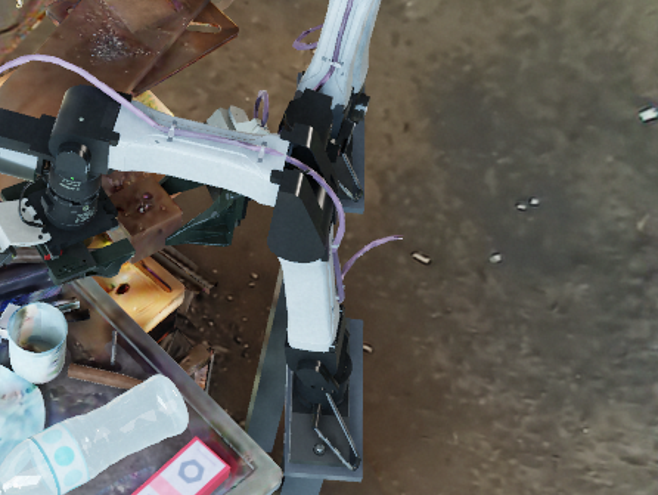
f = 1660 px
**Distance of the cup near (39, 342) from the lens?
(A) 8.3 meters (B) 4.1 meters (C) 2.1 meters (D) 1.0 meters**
(C) 2.1 meters

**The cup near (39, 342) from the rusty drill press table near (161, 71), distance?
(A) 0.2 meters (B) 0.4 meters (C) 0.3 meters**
(B) 0.4 meters

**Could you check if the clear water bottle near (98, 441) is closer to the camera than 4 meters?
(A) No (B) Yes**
(B) Yes

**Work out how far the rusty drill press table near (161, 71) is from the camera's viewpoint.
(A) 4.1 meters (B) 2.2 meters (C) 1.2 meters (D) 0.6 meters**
(B) 2.2 meters

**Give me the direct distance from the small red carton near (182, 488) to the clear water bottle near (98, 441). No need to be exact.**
0.1 meters

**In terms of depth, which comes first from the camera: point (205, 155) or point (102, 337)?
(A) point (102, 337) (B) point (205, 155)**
(B) point (205, 155)

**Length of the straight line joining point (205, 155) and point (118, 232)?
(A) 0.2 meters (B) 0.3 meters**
(B) 0.3 meters

